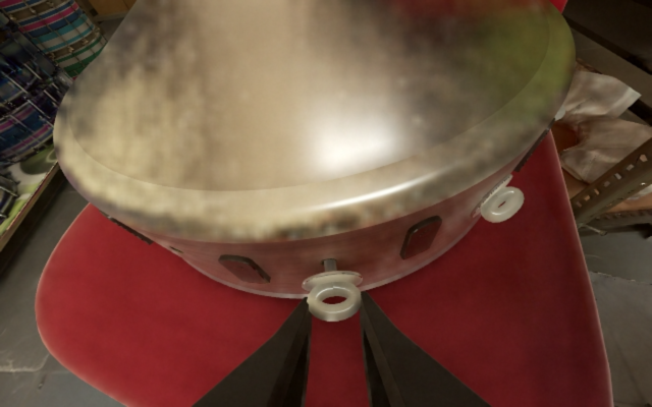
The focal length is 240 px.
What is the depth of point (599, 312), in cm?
29.9
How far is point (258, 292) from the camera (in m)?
0.160
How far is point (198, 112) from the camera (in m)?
0.097
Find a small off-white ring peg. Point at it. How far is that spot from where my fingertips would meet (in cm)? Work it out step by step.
Where the fingertips would meet: pixel (335, 305), depth ~ 10.9 cm
Small off-white ring peg: pixel (341, 285), depth ~ 10.2 cm
Ahead = object depth - fingertip depth = 10.2 - 10.9 = -0.7 cm
Right of the fingertips ~ 0.3 cm
Down from the fingertips ~ -1.2 cm
Straight-line distance = sqrt(ahead**2 + right**2 + down**2) = sqrt((-0.7)**2 + 0.3**2 + (-1.2)**2) = 1.4 cm
